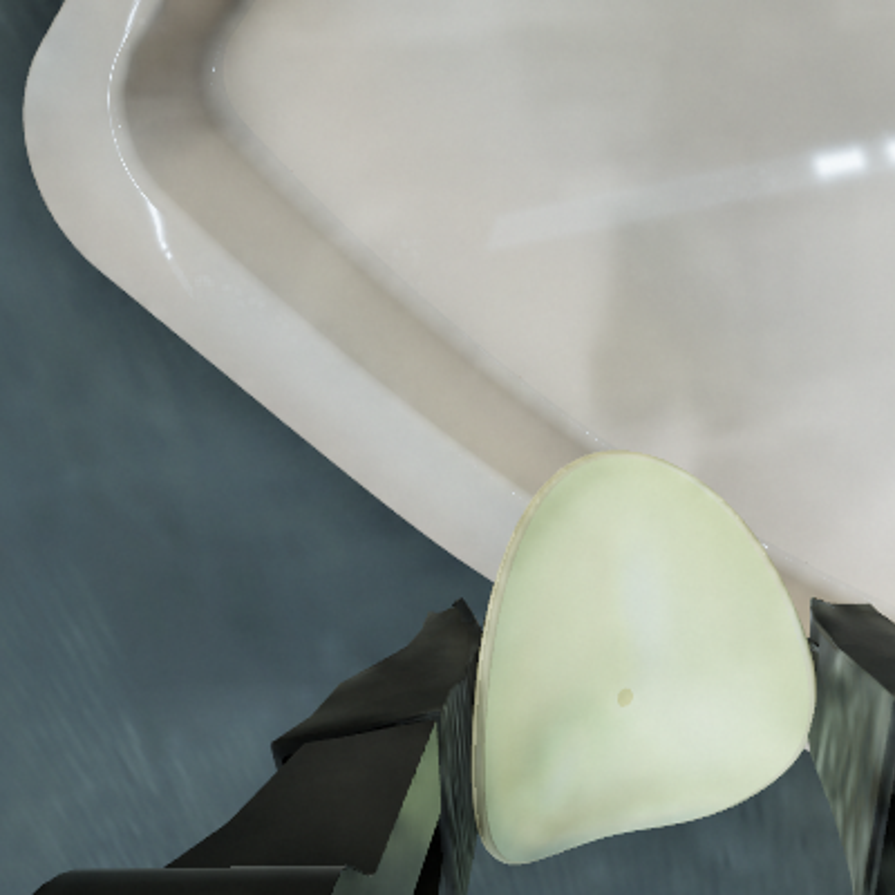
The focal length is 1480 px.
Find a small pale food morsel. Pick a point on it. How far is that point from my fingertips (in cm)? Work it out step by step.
Where the fingertips would meet: at (643, 655), depth ~ 15.8 cm
Small pale food morsel: at (647, 665), depth ~ 14.9 cm
Ahead = object depth - fingertip depth = 14.9 - 15.8 = -0.9 cm
Right of the fingertips ~ 0.0 cm
Down from the fingertips ~ 0.0 cm
Total distance = sqrt(ahead**2 + right**2 + down**2) = sqrt((-0.9)**2 + 0.0**2 + 0.0**2) = 0.9 cm
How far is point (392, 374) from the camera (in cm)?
17.1
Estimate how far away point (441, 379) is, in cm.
17.5
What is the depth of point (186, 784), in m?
0.220
